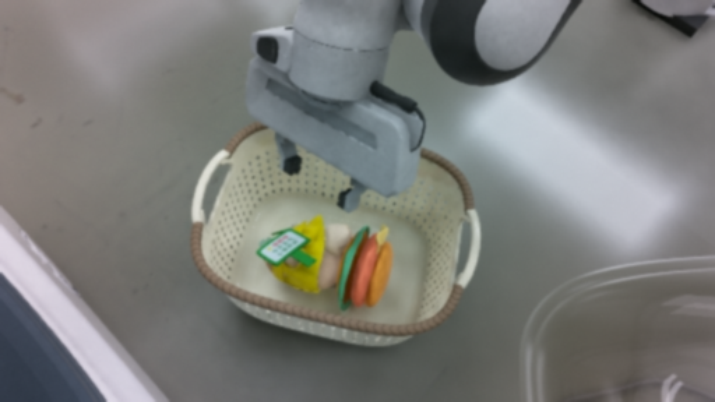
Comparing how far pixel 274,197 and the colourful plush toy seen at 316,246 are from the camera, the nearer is the colourful plush toy seen at 316,246.
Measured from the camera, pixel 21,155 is 31.4 in away.
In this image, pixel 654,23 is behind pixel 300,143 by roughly 17.4 in.
